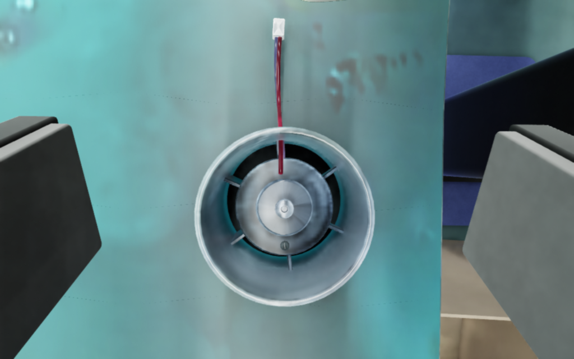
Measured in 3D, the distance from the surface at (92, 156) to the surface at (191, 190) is 45 mm.
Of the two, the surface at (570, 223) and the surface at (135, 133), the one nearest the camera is the surface at (570, 223).
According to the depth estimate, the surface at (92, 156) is 152 mm from the camera.
